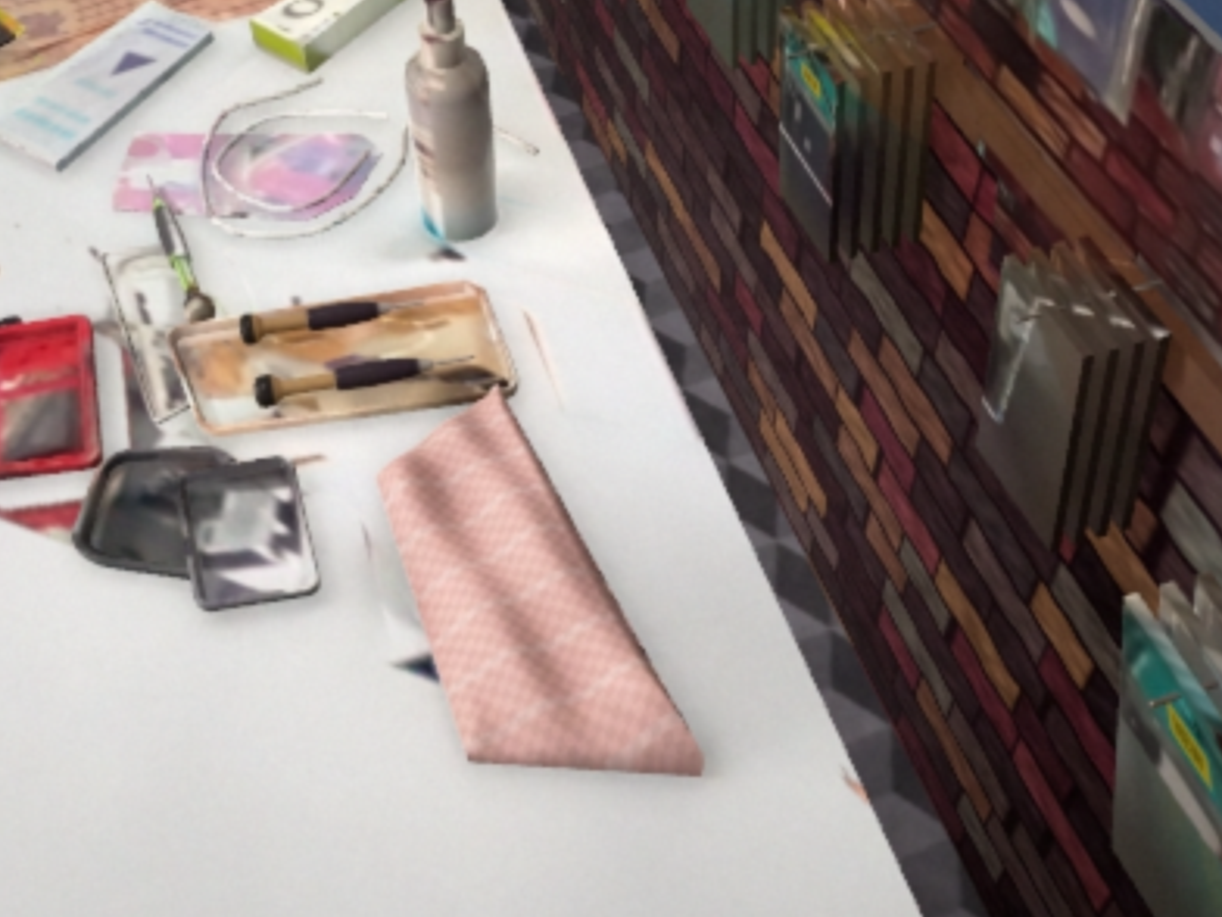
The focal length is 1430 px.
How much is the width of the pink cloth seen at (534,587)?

Around 9.2 centimeters across.

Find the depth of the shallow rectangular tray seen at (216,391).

81.0 centimeters or so.

